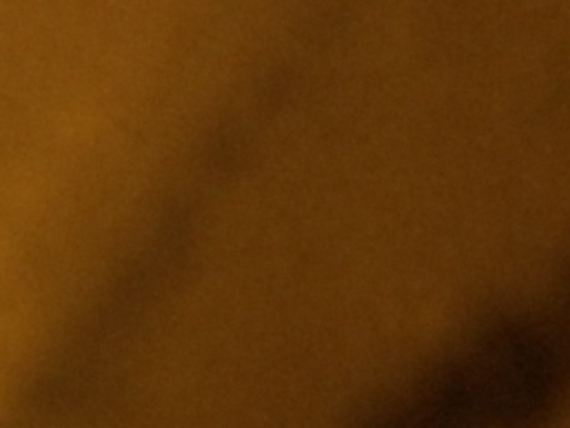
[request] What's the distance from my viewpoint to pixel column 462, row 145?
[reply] Around 143 millimeters.
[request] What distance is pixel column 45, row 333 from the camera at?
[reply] Around 139 millimeters.
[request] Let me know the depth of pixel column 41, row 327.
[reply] Around 139 millimeters.
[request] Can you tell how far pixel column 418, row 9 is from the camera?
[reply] Around 141 millimeters.
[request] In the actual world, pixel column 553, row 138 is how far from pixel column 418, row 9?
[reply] Around 17 millimeters.
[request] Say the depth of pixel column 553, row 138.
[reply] Around 147 millimeters.
